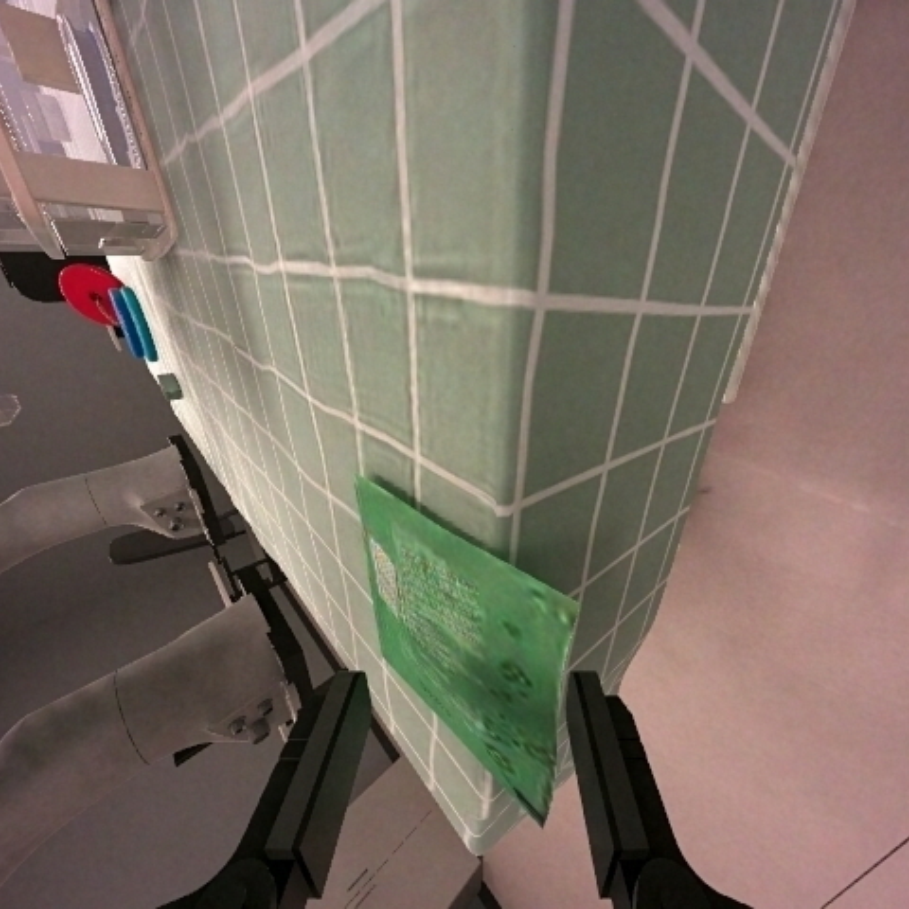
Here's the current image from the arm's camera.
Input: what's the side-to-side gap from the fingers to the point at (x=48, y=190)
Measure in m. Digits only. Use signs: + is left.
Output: +0.225
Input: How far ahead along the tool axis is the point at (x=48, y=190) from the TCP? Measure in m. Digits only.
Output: 0.166
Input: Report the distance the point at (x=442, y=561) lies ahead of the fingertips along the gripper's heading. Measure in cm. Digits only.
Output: 1.7
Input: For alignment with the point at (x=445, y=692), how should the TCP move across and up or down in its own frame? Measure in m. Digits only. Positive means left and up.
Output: [+0.009, -0.022]
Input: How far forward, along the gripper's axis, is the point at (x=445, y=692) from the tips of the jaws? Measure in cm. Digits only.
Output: 1.6
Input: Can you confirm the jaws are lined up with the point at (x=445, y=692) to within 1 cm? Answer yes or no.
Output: No
